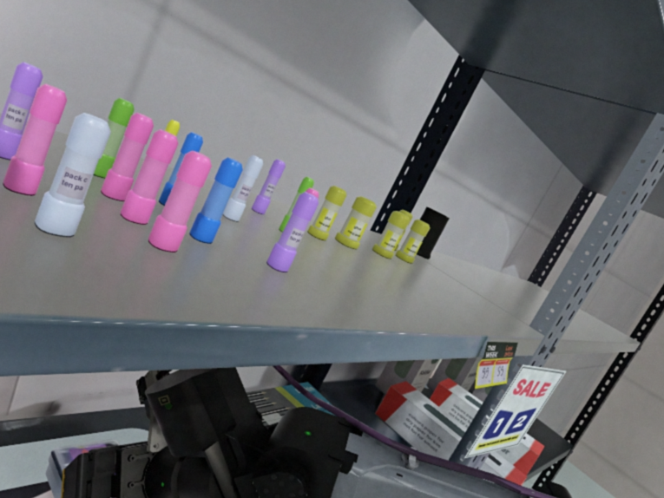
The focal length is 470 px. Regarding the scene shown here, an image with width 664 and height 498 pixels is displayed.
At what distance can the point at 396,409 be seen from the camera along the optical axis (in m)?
1.058

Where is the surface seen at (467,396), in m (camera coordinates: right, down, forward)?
(0.355, 0.386, 1.230)

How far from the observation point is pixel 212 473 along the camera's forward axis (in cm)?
38.6

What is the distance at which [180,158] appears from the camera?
426 millimetres

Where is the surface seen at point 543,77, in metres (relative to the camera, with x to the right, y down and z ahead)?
(0.344, -0.278, 0.757)

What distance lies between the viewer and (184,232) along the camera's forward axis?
0.333 m

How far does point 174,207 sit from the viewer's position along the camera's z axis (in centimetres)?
32.3

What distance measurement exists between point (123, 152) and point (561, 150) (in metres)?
1.133

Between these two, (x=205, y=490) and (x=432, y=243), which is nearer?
(x=205, y=490)

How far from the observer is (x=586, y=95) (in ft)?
2.440

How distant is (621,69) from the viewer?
0.593 meters

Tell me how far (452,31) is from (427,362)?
0.756 metres

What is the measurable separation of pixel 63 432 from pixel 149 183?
0.480m

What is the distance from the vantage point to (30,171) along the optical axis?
306mm

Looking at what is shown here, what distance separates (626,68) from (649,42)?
9.0 cm

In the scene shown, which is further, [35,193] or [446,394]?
[446,394]

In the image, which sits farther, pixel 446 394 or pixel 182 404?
pixel 446 394
